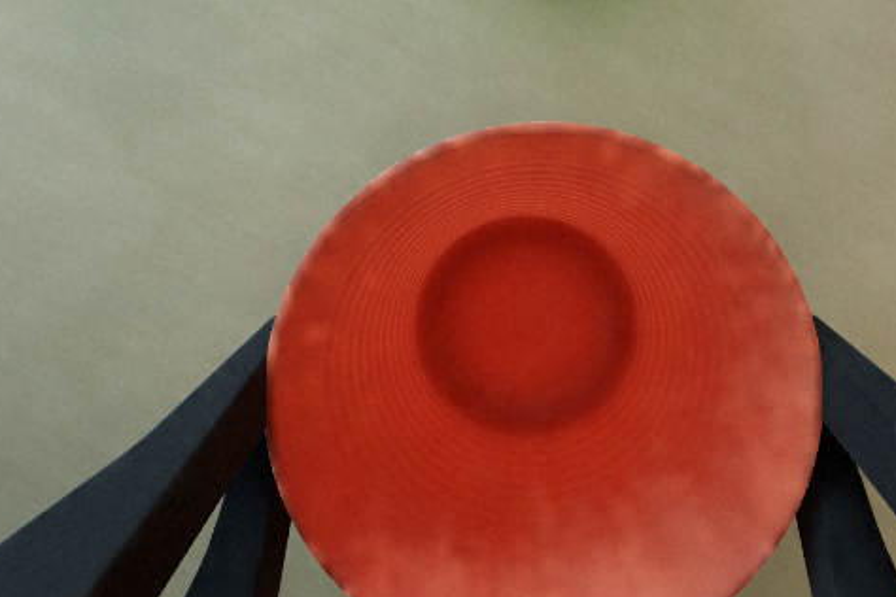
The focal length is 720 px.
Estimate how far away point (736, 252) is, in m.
0.108
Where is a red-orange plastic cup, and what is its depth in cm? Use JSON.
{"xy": [588, 378], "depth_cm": 18.3}
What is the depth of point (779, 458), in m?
0.107
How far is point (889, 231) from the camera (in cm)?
20.4
